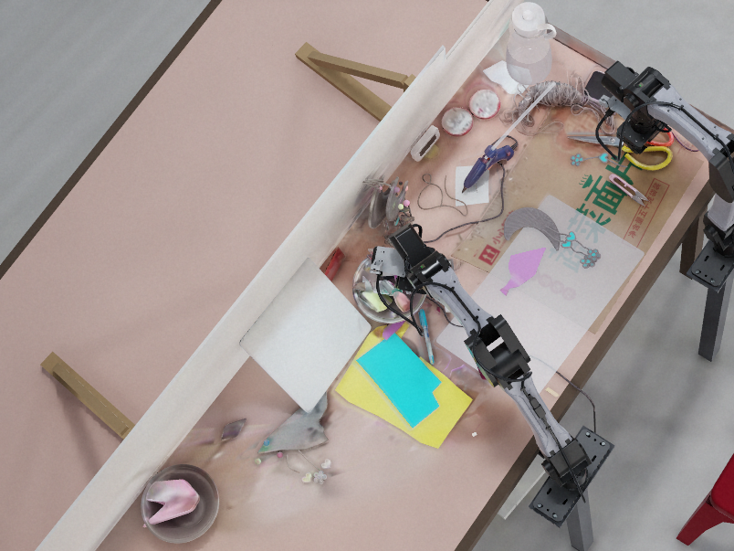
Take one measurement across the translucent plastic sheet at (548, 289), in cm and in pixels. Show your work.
Real size ≈ 25.2 cm
Endpoints: (503, 255), (592, 323)
Size in the image = √((592 − 503)² + (323 − 255)²) = 112 px
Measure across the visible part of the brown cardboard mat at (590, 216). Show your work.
Real size ≈ 36.2 cm
Endpoints: (513, 168), (647, 252)
Size in the image = √((647 − 513)² + (252 − 168)²) = 158 px
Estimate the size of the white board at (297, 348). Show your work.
Real size ≈ 23.8 cm
Endpoints: (273, 378), (342, 293)
Size in the image = √((342 − 273)² + (378 − 293)²) = 109 px
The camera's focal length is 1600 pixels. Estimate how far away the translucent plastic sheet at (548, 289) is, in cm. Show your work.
Distance = focal length × real size ÷ size in the image = 1600 × 25.2 ÷ 112 = 360.0 cm
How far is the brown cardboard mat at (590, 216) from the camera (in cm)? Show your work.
Distance = focal length × real size ÷ size in the image = 1600 × 36.2 ÷ 158 = 366.6 cm
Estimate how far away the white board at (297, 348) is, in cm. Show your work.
Distance = focal length × real size ÷ size in the image = 1600 × 23.8 ÷ 109 = 349.4 cm
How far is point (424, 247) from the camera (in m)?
3.300
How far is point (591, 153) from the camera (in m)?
3.627
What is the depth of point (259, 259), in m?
3.623
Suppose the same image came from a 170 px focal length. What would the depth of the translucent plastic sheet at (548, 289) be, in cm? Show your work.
Distance = focal length × real size ÷ size in the image = 170 × 25.2 ÷ 112 = 38.2 cm
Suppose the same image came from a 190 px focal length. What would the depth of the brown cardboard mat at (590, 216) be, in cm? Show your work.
Distance = focal length × real size ÷ size in the image = 190 × 36.2 ÷ 158 = 43.5 cm
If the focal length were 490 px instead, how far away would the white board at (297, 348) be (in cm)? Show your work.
Distance = focal length × real size ÷ size in the image = 490 × 23.8 ÷ 109 = 107.0 cm
